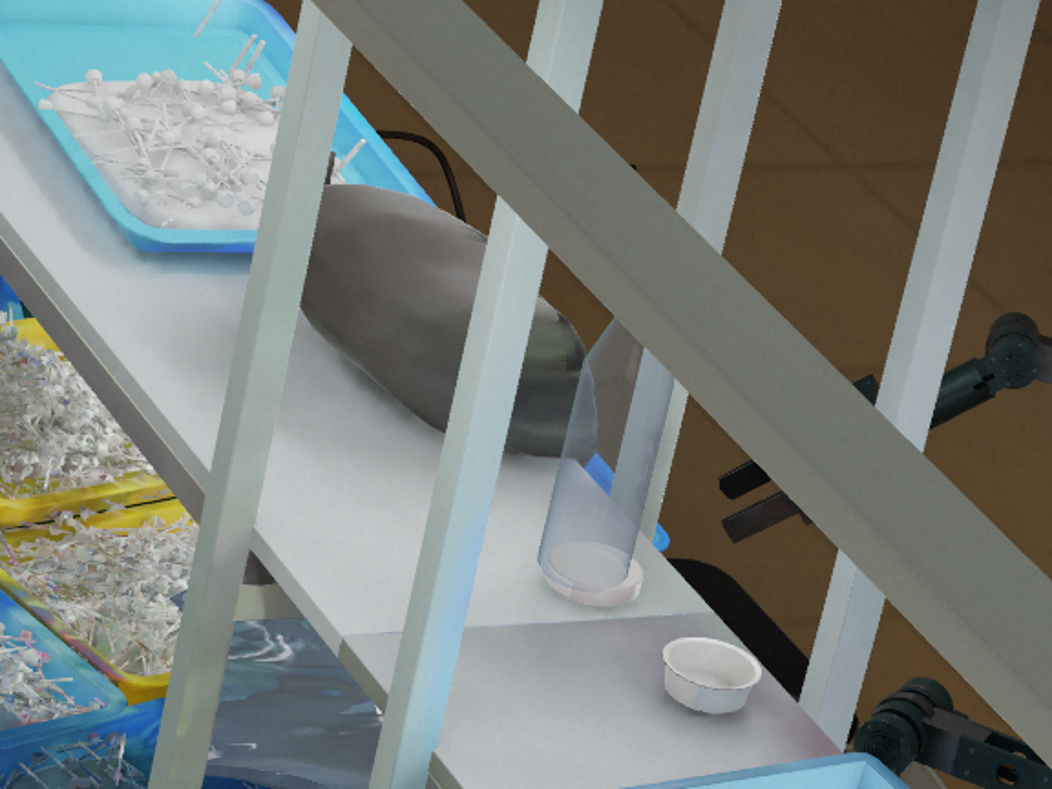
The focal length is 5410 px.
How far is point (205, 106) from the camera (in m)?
4.43
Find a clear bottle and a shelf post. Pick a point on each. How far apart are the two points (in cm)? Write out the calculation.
Clear bottle: at (614, 483), depth ~ 380.5 cm
Shelf post: at (919, 393), depth ~ 367.5 cm
Offset in the image plane ~ 21.6 cm
Depth offset = 380.5 - 367.5 = 13.0 cm
Straight-line distance = sqrt(offset in the image plane**2 + depth offset**2) = sqrt(21.6**2 + 13.0**2) = 25.2 cm
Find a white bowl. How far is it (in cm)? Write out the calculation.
Position in the image: (725, 678)
Edges: (664, 675), (759, 675)
Size in the image = 759 - 664 = 95 px
Real size ~ 6.6 cm
Depth = focal length * real size / size in the image = 5410 * 6.6 / 95 = 375.9 cm
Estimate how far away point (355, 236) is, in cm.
403.2
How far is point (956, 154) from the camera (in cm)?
360.0
